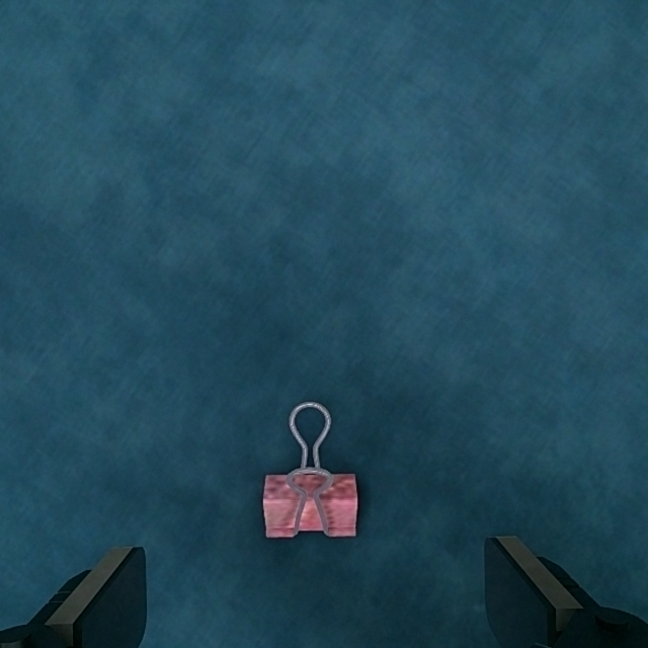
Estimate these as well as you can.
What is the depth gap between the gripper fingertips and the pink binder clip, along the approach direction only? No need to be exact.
about 5cm
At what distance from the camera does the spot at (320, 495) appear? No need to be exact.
about 19cm
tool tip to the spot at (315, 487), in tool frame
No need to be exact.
left by 0cm, up by 1cm, forward by 5cm
